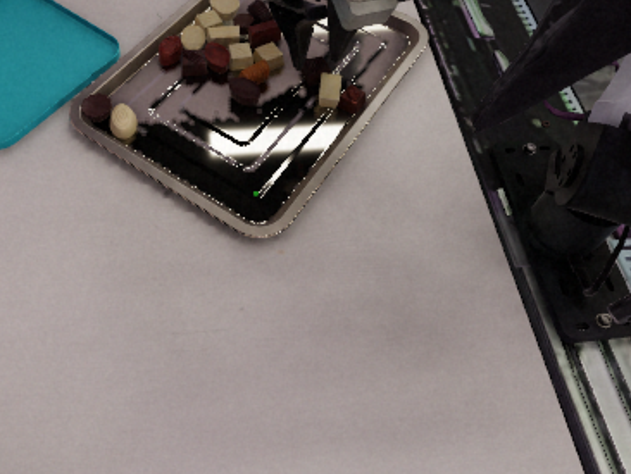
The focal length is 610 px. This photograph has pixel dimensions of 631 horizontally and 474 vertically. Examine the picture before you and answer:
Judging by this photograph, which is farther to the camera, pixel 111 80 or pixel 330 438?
pixel 111 80

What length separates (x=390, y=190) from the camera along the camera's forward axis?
0.59m

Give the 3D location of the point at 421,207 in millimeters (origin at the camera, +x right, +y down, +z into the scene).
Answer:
(98, -29, 590)

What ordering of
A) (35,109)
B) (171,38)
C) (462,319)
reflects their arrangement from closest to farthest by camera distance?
(462,319), (35,109), (171,38)

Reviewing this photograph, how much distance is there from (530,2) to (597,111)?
0.34 m

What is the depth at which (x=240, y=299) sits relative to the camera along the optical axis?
0.52 m

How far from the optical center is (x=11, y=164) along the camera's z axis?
0.56 metres

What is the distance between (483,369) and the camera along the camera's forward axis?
20.52 inches

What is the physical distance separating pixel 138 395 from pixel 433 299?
0.844 ft

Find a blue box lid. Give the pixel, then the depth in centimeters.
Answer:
[12,26], 64.1 centimeters

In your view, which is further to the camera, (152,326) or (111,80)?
(111,80)

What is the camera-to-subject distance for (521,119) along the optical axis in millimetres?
655

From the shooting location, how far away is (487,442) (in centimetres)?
49.4

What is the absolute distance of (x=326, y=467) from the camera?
18.47 inches

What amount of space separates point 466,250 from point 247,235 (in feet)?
0.65

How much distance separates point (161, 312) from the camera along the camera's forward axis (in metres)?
0.51

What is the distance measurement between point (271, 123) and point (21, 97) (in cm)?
26.2

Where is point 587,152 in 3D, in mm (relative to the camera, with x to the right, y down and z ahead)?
(196, -63, 463)
